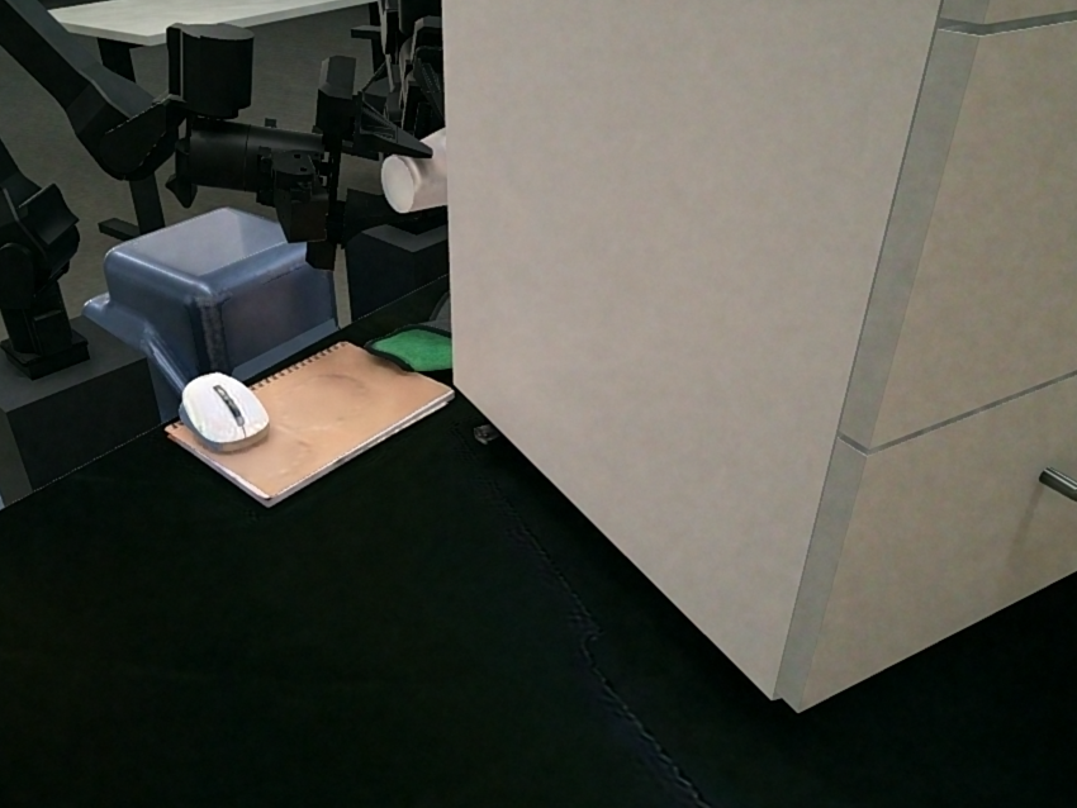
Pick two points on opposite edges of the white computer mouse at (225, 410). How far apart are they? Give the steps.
Real size: about 5.7 cm
Opposite edges: (199, 437), (248, 388)
Size in pixels = sqrt((248 - 199)^2 + (437 - 388)^2) = 69 px
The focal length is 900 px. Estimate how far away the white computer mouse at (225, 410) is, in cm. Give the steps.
Depth = focal length * real size / size in pixels = 900 * 5.7 / 69 = 74.3 cm
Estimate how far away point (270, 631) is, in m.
0.577
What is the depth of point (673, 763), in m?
0.487
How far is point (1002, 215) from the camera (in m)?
0.336
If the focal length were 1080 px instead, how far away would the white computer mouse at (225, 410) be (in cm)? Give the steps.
Depth = focal length * real size / size in pixels = 1080 * 5.7 / 69 = 89.2 cm
